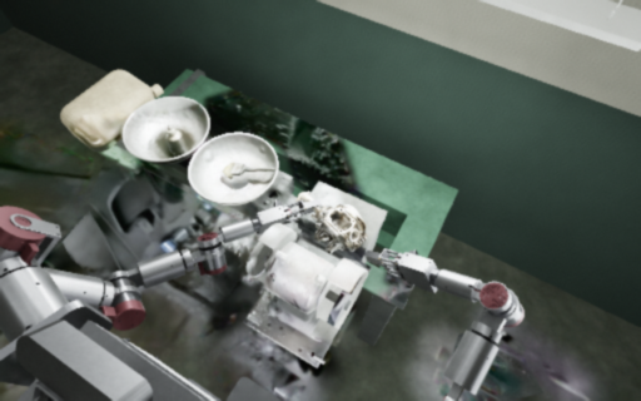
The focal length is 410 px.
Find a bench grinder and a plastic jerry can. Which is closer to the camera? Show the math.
Bench grinder: at (298, 291), depth: about 102.5 cm
Plastic jerry can: at (100, 107), depth: about 151.1 cm
Depths: 102.5 < 151.1
Closer to the camera: bench grinder
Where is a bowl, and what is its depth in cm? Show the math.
Pixel: (184, 112)
Endpoints: (122, 130), (209, 130)
Apparent span = 209 - 122 = 87 px
Actual span: about 31.1 cm
Distance from the camera = focal length * actual span / apparent span = 410 * 31.1 / 87 = 146.6 cm
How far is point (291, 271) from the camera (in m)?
1.03
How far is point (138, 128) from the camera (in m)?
1.57
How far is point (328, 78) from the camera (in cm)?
198.2
